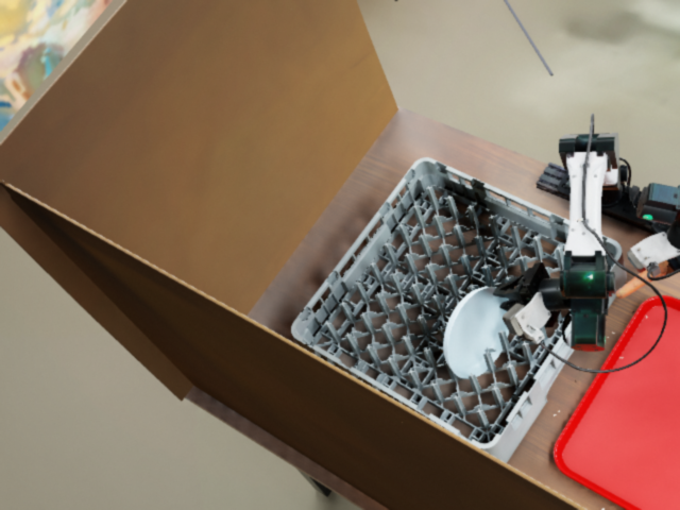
Estimate the camera's range to the spot at [404, 235].
Answer: 7.3 feet
Any idea how far the gray dishwasher rack at [436, 173] is from the spot at [316, 213]?
Answer: 0.9 feet
The spot at [542, 337] further away than the gray dishwasher rack at [436, 173]?
Answer: no
